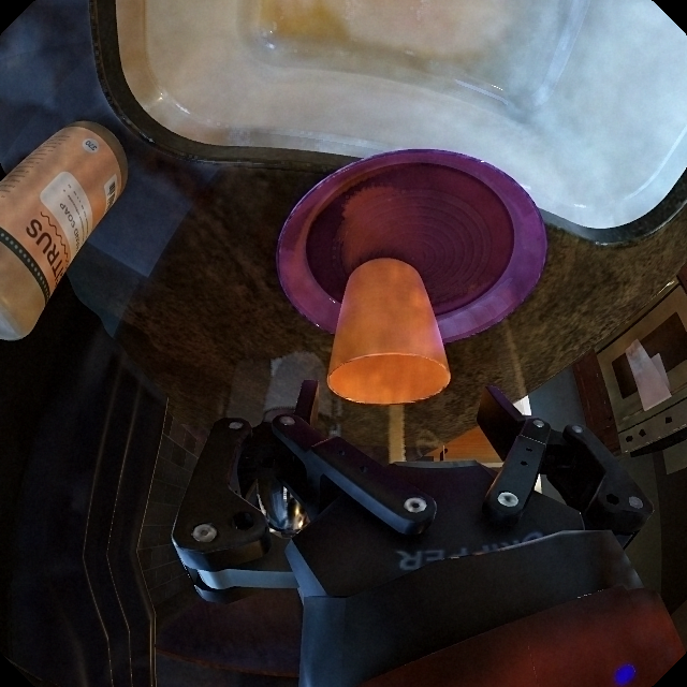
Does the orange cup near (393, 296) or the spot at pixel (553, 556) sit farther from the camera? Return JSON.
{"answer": "orange cup near (393, 296)"}
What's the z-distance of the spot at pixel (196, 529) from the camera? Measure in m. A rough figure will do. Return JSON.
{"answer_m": 0.06}
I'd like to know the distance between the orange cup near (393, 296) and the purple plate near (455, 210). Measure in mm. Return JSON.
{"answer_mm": 69}
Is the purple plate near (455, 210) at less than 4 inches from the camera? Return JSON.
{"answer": false}
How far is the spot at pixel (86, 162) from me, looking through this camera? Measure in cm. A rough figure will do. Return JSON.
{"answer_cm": 11}
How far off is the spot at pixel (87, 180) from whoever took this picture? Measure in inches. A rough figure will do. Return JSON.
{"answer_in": 4}
